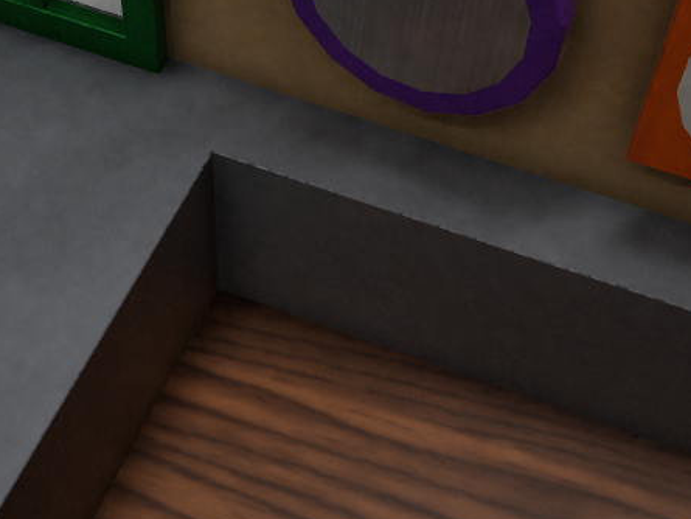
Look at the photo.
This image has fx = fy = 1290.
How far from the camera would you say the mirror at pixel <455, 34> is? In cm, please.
23.8 cm
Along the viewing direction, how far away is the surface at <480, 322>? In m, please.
0.293 m
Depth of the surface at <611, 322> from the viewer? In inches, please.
10.8 in
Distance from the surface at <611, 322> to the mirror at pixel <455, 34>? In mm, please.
76 mm
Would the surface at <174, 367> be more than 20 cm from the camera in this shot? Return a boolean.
true
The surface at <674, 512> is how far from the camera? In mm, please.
296 mm
